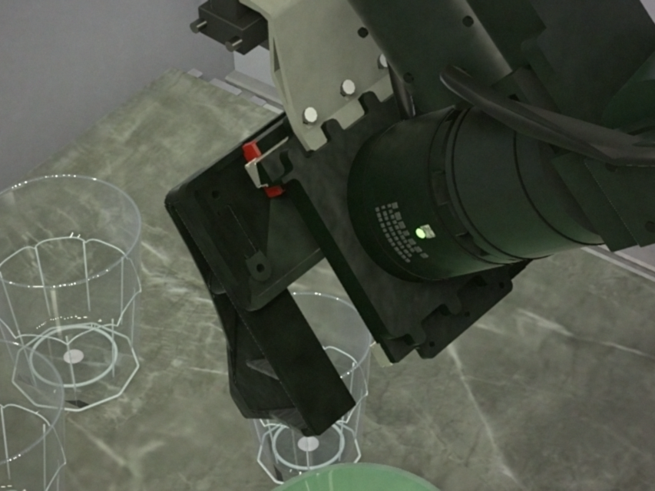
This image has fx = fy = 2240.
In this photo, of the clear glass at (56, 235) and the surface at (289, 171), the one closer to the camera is the surface at (289, 171).
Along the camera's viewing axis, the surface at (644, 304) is one hundred thirteen centimetres out.
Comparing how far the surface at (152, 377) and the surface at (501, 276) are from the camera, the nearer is the surface at (501, 276).
